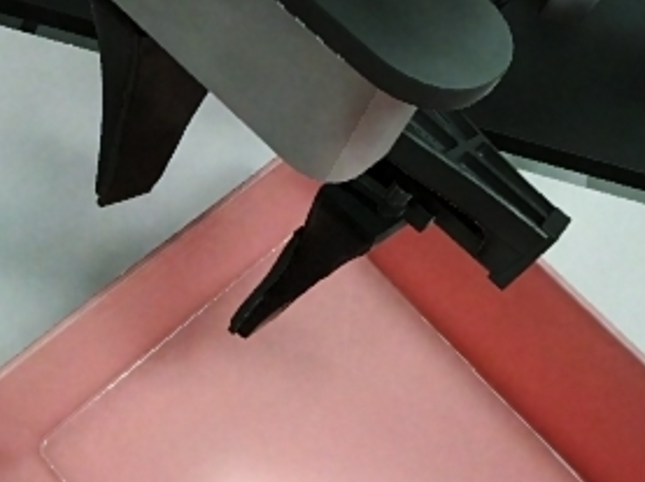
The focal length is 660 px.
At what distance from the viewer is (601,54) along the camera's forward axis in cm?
50.6

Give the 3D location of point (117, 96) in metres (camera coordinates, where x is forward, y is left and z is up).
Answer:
(0.194, 0.062, 0.042)

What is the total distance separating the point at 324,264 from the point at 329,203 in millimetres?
22

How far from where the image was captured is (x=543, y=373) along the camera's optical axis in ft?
1.125

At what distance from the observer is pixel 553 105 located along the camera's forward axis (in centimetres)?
47.9

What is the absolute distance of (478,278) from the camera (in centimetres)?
33.6

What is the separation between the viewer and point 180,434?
1.085ft

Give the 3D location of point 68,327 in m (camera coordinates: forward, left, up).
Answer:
(0.249, 0.102, -0.034)

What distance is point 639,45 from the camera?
1.693 feet

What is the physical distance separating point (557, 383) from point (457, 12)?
285mm

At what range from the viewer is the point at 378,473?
0.345 m

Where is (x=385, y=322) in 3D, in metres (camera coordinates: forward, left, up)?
(0.381, -0.034, -0.048)

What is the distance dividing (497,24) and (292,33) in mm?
27

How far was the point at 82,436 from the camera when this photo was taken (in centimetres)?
32.0

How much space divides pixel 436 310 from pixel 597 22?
27.2cm

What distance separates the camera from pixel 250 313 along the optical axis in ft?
0.669

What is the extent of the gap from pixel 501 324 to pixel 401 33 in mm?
279
